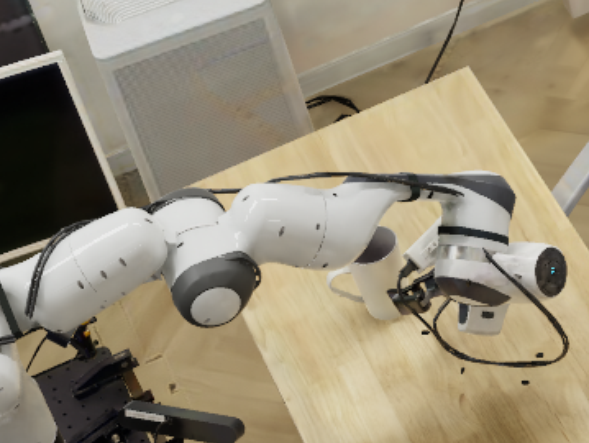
Tell me: pixel x=0, y=283 or pixel x=279, y=437, which is nearer the camera? Reply in plain English. It looks like pixel x=0, y=283 is nearer.
Calculate the distance from pixel x=12, y=435 to pixel x=274, y=109. In meters, please. Reply in plain English. Best guess: 1.66 m.
For this image, determine the depth of pixel x=292, y=151. In meters, please. Reply in plain English. 4.85 m from the camera.
Does pixel x=379, y=109 fall at a range of less than 2.5 m from the camera? no
Is pixel x=274, y=109 set back farther from the camera than pixel x=12, y=435? yes
For this image, determine the depth of pixel x=117, y=327. In meters, please. Reply in plain English. Close to 5.67 m.
